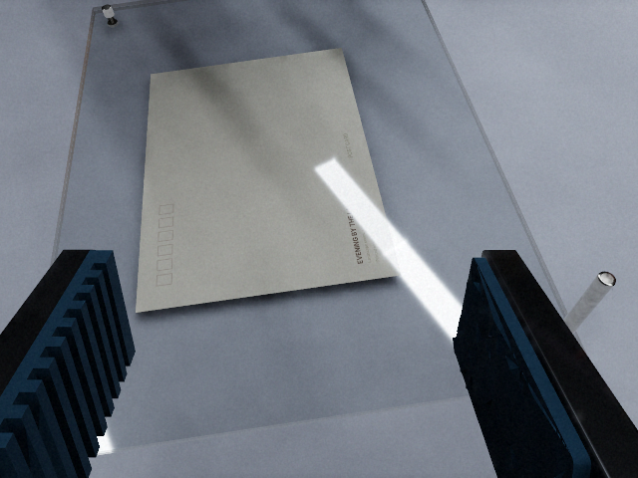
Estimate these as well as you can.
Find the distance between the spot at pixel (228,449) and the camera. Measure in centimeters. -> Approximately 22.4 centimeters.
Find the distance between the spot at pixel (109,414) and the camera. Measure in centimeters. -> Approximately 9.1 centimeters.
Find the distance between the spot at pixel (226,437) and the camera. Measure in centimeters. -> Approximately 22.7 centimeters.
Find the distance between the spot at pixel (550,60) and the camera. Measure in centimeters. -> Approximately 35.3 centimeters.
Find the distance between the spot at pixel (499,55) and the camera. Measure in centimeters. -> Approximately 35.9 centimeters.
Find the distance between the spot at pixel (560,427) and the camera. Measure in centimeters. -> Approximately 6.4 centimeters.
